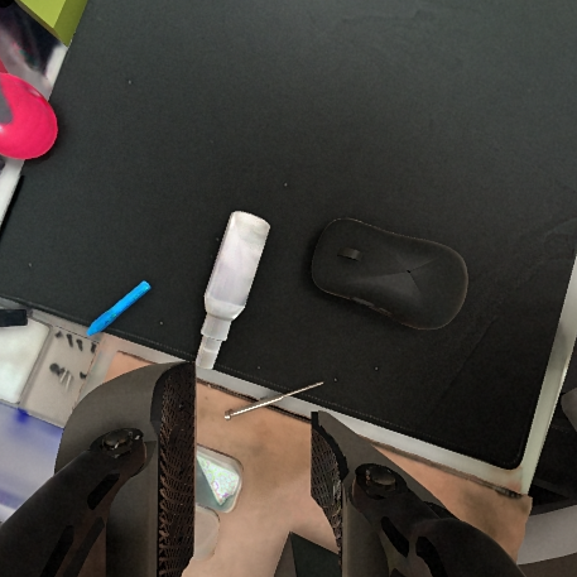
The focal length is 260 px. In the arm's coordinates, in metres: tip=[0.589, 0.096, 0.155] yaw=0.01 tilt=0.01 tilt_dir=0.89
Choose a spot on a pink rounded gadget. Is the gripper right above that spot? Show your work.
Pink rounded gadget: at (13, 107)
Where the gripper would land: (255, 358)
Gap right in the picture ≈ -0.162 m
Gap up in the picture ≈ 0.175 m
Picture right, in the arm's axes = (cos(yaw), sin(yaw)) = (cos(0.01), sin(0.01)) = (1.000, 0.010)
Picture up, in the arm's axes = (-sin(yaw), cos(yaw)) = (-0.010, 1.000)
Move = gap right × picture right + gap up × picture up = -0.162 × (1.000, 0.010) + 0.175 × (-0.010, 1.000) = (-0.164, 0.173) m
New position = tip + move = (0.589, 0.096) + (-0.164, 0.173) = (0.425, 0.269) m
Length of the move = √((-0.164)² + 0.173²) = 0.238 m
Lined up (within 0.02 m)? 0.238 ≥ 0.02, so no
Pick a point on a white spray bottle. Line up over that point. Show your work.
White spray bottle: at (219, 303)
Where the gripper would land: (255, 358)
Gap right in the picture ≈ -0.025 m
Gap up in the picture ≈ 0.044 m
Picture right, in the arm's axes = (cos(yaw), sin(yaw)) = (cos(0.01), sin(0.01)) = (1.000, 0.010)
Picture up, in the arm's axes = (-sin(yaw), cos(yaw)) = (-0.010, 1.000)
Move = gap right × picture right + gap up × picture up = -0.025 × (1.000, 0.010) + 0.044 × (-0.010, 1.000) = (-0.025, 0.044) m
New position = tip + move = (0.589, 0.096) + (-0.025, 0.044) = (0.564, 0.140) m
Length of the move = √((-0.025)² + 0.044²) = 0.051 m
Already lined up (within 0.02 m)? 0.051 ≥ 0.02, so no
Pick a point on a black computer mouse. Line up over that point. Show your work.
Black computer mouse: at (350, 263)
Where the gripper would land: (255, 358)
Gap right in the picture ≈ 0.067 m
Gap up in the picture ≈ 0.072 m
Picture right, in the arm's axes = (cos(yaw), sin(yaw)) = (cos(0.01), sin(0.01)) = (1.000, 0.010)
Picture up, in the arm's axes = (-sin(yaw), cos(yaw)) = (-0.010, 1.000)
Move = gap right × picture right + gap up × picture up = 0.067 × (1.000, 0.010) + 0.072 × (-0.010, 1.000) = (0.066, 0.073) m
New position = tip + move = (0.589, 0.096) + (0.066, 0.073) = (0.655, 0.169) m
Length of the move = √(0.066² + 0.073²) = 0.098 m
Already lined up (within 0.02 m)? 0.098 ≥ 0.02, so no
